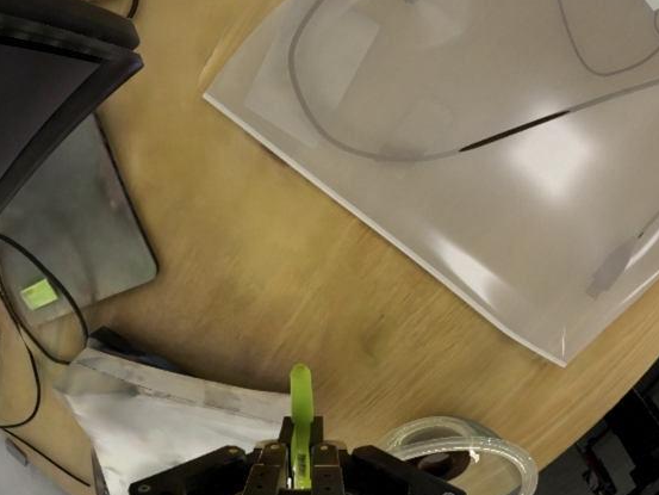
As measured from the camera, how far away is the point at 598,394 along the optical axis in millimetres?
283

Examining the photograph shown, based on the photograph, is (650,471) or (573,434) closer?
(573,434)

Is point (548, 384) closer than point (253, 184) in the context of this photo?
No

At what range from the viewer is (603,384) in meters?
0.28

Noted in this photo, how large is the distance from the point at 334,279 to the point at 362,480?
0.516 feet

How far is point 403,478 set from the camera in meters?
0.12

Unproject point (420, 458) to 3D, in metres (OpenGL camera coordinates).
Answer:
(0.085, -0.193, -0.292)

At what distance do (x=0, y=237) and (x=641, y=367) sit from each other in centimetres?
63.2

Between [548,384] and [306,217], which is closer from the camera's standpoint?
[306,217]

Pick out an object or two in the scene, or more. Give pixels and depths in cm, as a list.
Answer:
- black cable (8,308): 32.8 cm
- clear plastic bag (414,91): 21.9 cm

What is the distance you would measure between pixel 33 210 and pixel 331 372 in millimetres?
333

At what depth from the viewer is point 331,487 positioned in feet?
0.37

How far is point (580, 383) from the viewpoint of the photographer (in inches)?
11.06

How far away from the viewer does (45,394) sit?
0.38 meters

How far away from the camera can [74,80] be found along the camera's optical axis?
0.216 ft

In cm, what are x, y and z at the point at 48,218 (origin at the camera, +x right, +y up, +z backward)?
(-27.4, 3.0, -28.4)

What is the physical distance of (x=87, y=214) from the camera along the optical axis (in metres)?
0.28

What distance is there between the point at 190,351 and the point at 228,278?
3.55 inches
